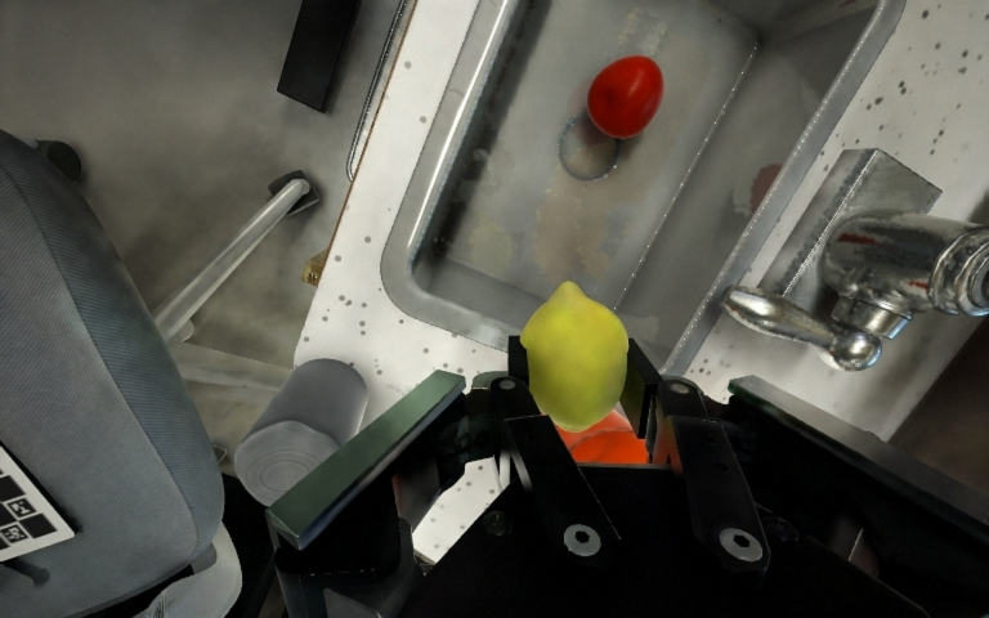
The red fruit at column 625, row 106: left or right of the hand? right
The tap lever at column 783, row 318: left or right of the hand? right
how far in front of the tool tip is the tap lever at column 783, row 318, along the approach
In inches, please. 1.6
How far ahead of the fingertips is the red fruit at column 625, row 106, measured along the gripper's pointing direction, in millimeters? 98
